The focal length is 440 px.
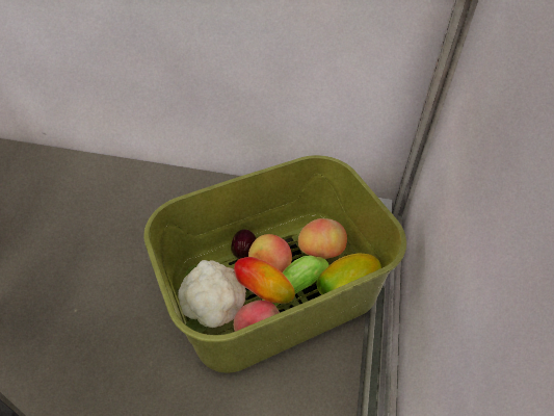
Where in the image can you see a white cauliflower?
[212,295]

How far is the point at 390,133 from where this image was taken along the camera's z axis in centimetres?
85.8

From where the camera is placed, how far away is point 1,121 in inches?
42.13

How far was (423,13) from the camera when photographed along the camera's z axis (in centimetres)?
67.9

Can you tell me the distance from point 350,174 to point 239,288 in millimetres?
283

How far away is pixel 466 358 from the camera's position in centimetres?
44.2

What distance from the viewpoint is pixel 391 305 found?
33.61 inches

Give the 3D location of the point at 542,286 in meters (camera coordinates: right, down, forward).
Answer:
(0.187, 0.055, 0.311)

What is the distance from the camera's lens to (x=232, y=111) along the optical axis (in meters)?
0.900

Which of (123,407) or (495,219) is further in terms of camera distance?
(123,407)

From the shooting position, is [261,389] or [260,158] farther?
[260,158]

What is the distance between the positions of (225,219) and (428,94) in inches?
16.66

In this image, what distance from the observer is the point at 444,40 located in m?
0.692

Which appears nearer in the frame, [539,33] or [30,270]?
[539,33]

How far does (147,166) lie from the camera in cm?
104.3

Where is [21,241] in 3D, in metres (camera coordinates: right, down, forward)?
(-0.524, 0.069, 0.897)

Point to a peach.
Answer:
(318, 236)

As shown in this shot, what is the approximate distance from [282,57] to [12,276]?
65.6 cm

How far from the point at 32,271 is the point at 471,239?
782 mm
